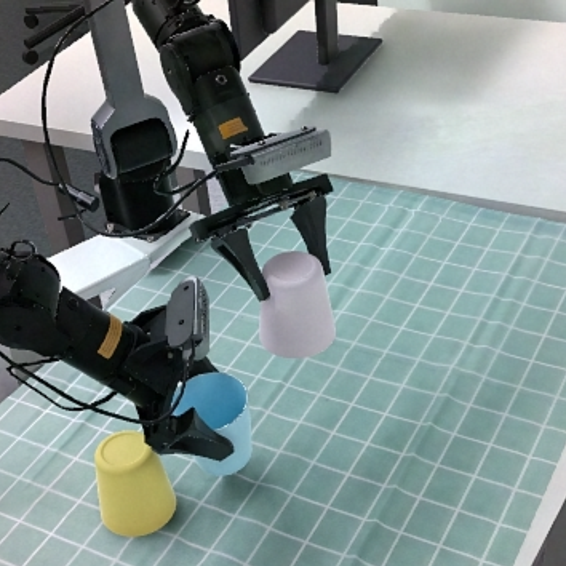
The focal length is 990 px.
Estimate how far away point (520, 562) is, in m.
0.893
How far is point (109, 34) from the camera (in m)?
1.154
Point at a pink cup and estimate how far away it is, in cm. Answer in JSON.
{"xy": [306, 306], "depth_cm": 91.9}
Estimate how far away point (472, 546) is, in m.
0.911
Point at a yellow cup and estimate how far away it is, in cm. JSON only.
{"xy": [127, 483], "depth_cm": 91.9}
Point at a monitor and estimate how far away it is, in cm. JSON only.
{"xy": [325, 55], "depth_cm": 169.2}
